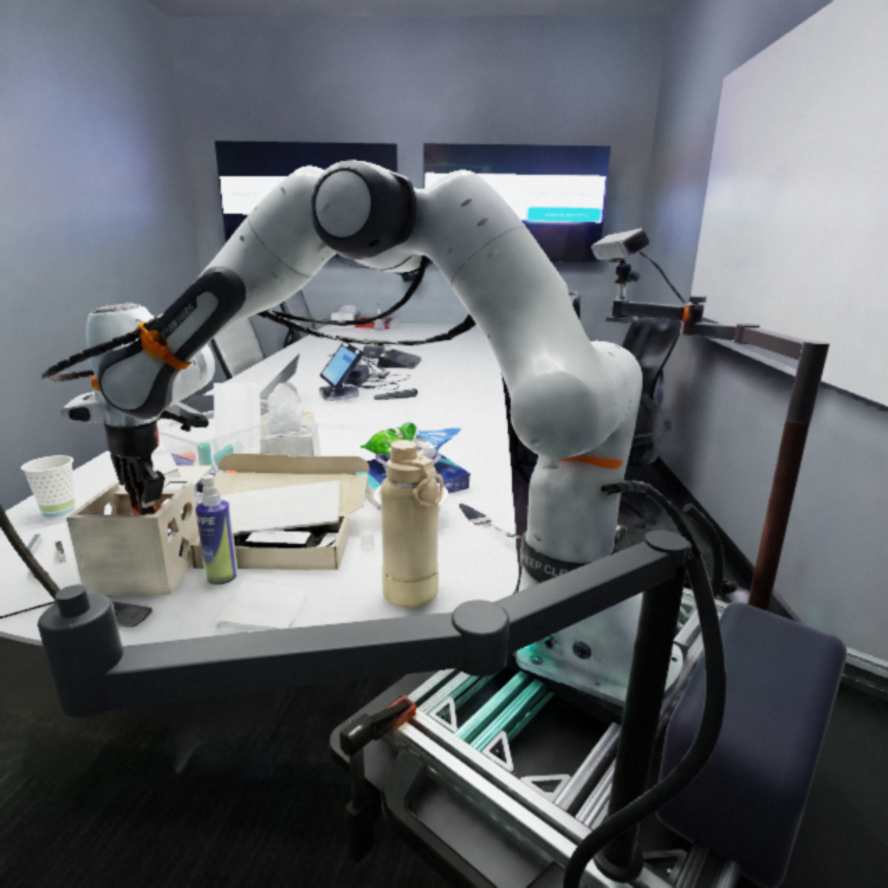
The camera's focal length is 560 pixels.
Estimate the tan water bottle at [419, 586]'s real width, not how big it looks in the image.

88 millimeters

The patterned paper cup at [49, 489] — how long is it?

138 millimeters

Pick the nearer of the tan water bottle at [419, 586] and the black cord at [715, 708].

the black cord

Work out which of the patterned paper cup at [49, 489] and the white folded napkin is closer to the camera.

the white folded napkin

